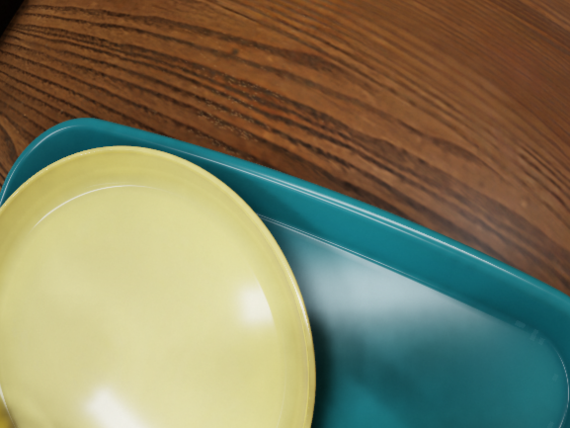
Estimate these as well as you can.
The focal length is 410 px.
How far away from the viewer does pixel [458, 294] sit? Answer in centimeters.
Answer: Roughly 14.2 cm from the viewpoint.
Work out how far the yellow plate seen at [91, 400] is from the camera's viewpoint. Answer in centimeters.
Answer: About 15.5 cm from the camera.
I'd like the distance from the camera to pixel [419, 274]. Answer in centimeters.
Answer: Approximately 14.6 cm.
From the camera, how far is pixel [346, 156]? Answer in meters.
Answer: It's 0.165 m away.
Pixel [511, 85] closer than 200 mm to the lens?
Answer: yes
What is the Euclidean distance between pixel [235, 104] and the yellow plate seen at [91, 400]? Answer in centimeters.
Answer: Estimated: 15.1 cm.
